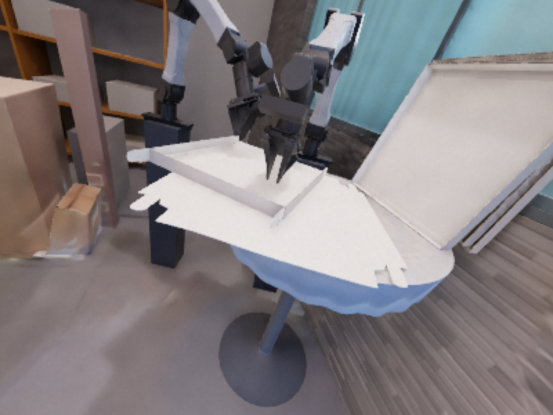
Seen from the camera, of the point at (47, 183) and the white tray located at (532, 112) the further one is the point at (47, 183).
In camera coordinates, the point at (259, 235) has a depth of 372 mm.
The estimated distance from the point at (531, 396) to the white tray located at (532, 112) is 539 mm.
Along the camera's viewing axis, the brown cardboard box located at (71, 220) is 976 mm out.
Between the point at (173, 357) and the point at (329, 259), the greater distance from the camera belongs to the point at (173, 357).
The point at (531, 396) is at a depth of 451 mm.
